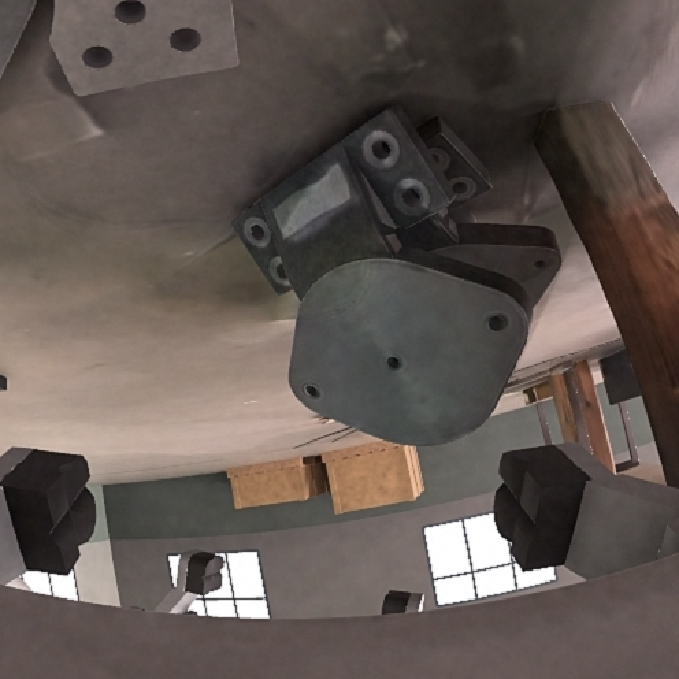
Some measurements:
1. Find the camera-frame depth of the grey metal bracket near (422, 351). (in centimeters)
approx. 29.9 centimeters
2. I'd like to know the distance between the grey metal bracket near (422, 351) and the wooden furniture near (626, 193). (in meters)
approx. 0.160 meters
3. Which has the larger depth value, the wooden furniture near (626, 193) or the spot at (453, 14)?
the wooden furniture near (626, 193)
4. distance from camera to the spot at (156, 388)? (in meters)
approx. 0.883 meters
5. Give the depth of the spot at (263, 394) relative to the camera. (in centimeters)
approx. 114.6 centimeters
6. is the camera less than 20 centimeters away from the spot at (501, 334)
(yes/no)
no
